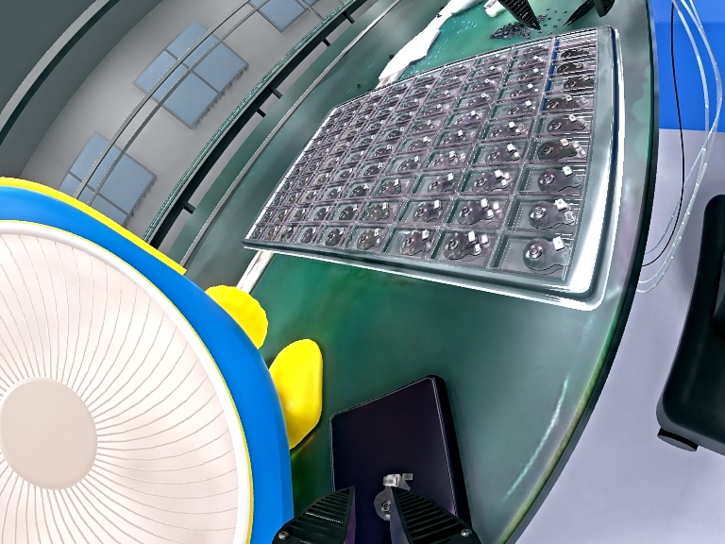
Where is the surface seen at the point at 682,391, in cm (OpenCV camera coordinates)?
(49.8, 18.6, 34.2)

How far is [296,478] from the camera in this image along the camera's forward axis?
0.201 meters

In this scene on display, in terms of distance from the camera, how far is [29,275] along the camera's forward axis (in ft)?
0.347

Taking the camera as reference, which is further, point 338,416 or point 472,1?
point 472,1

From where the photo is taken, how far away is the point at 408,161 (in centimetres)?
29.8

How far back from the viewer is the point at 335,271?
0.298 m

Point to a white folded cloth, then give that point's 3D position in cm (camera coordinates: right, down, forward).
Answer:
[422,41], at (10.1, -38.9, 48.0)

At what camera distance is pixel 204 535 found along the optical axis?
111 millimetres

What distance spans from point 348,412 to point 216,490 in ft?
0.295

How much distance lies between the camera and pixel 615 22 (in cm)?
20.9

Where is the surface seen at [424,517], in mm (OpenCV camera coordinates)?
(23, 89, 101)

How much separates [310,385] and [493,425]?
13.1 centimetres

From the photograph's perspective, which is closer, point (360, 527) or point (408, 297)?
point (360, 527)

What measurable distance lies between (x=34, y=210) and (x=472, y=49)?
0.473 meters

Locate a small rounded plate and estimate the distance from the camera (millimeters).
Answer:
[545, 215], 175 millimeters

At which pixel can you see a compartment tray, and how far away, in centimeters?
(464, 132), 26.7 centimeters

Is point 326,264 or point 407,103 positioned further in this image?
point 407,103

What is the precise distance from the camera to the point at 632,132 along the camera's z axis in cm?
15.9

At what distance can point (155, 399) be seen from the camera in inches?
5.28

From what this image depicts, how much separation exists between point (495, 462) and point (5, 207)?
0.276 metres
